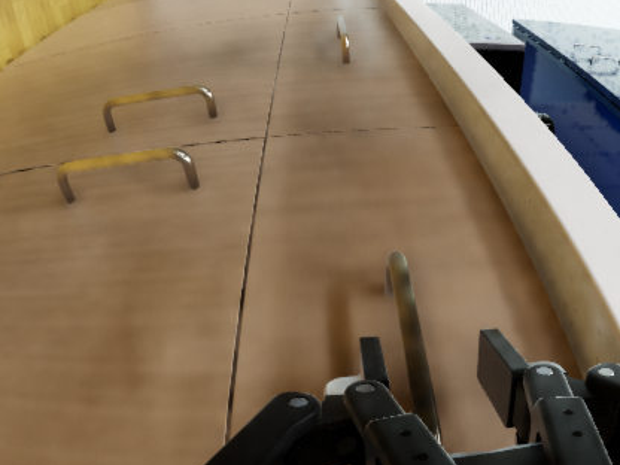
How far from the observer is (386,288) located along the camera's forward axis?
21.6 cm

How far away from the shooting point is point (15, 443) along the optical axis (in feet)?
0.544

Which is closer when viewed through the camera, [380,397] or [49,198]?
[380,397]

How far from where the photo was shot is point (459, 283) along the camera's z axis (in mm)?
221

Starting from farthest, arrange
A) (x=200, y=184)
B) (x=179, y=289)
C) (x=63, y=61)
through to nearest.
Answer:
(x=63, y=61)
(x=200, y=184)
(x=179, y=289)

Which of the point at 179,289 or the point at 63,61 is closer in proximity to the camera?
the point at 179,289

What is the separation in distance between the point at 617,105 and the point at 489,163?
3.004 ft

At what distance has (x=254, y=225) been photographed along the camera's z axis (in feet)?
0.887

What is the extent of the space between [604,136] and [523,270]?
1142 mm

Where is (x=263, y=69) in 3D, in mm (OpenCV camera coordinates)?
(-52, -179, 479)

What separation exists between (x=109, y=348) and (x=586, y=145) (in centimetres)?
137.7

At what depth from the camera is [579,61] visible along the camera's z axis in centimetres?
109.5

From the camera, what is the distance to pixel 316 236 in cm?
25.8

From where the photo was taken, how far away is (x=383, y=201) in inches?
10.92

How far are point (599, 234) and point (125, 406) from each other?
235 millimetres

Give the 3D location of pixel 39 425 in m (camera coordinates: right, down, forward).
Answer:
(-0.126, 0.088, 0.174)

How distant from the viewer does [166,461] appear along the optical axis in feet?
0.529
